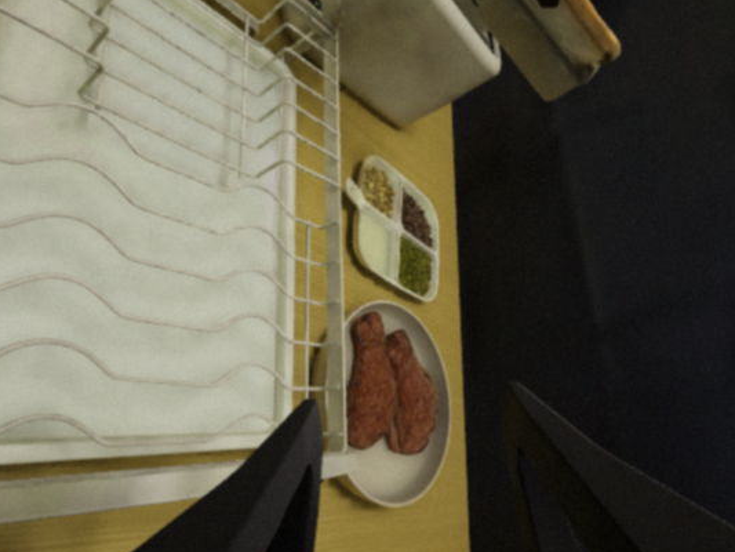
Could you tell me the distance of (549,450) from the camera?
0.249ft

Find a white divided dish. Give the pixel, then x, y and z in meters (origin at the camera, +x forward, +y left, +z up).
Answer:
[379, 258], at (0.577, -0.017, 0.020)

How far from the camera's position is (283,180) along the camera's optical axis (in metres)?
0.464

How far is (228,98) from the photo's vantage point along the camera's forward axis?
444 mm

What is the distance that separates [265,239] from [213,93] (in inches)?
5.29

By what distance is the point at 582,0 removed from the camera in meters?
0.377

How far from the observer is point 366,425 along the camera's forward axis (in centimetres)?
47.0

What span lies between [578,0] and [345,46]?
259mm

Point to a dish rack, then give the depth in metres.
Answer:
[309, 11], 0.459 metres

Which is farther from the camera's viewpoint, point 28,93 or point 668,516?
point 28,93

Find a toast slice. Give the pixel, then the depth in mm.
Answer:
(541, 47), 421 mm

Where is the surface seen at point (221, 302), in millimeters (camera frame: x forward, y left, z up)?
(384, 115, -22)

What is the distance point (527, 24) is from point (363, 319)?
317 millimetres

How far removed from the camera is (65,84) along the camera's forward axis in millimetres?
338

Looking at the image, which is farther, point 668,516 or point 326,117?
point 326,117

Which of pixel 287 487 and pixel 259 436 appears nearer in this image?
pixel 287 487

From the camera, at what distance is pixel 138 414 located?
31.7 cm

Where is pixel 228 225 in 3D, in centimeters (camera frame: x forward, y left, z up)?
(40.8, 11.5, 4.1)

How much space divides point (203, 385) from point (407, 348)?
11.14 inches

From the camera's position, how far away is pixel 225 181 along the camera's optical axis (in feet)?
1.371
